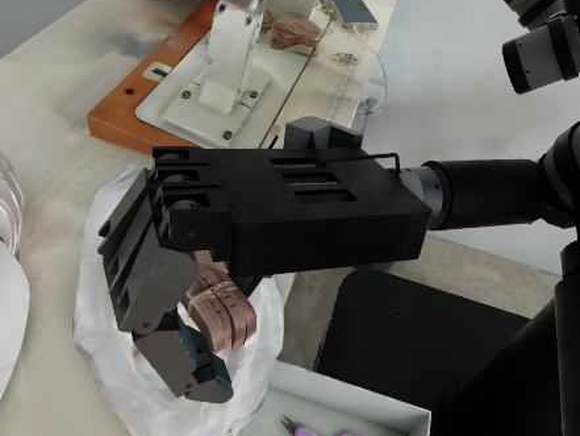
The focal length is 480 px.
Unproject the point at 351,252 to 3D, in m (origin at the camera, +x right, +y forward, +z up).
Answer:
(0.036, 0.276, -0.020)

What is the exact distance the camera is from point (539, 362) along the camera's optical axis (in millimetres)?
631

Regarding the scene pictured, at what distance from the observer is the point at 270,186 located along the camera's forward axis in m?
0.286

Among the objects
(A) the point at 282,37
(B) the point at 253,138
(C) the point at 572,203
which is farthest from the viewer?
(A) the point at 282,37

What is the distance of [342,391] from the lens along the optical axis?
1.802 feet

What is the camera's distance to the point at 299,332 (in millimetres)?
1406

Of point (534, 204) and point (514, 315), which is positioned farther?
point (514, 315)

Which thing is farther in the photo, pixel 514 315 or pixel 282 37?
pixel 514 315

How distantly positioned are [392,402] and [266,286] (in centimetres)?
19.2

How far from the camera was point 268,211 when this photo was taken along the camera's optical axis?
258 millimetres

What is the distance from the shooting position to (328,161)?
1.051 feet

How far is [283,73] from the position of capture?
853 millimetres

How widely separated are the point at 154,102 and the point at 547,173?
1.790 ft

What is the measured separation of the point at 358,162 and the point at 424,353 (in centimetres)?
73.4

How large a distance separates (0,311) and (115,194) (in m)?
0.158

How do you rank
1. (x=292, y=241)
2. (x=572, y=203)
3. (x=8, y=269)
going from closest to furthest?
(x=292, y=241)
(x=572, y=203)
(x=8, y=269)

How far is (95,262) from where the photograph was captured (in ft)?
1.561

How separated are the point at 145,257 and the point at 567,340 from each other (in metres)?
0.251

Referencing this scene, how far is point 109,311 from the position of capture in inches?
17.78

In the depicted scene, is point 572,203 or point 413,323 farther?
point 413,323

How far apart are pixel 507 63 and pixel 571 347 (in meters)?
0.386

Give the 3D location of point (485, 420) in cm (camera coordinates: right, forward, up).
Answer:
(31.2, 75.7, -32.2)

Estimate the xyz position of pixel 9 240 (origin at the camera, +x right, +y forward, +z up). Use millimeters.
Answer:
(-288, 508, -23)
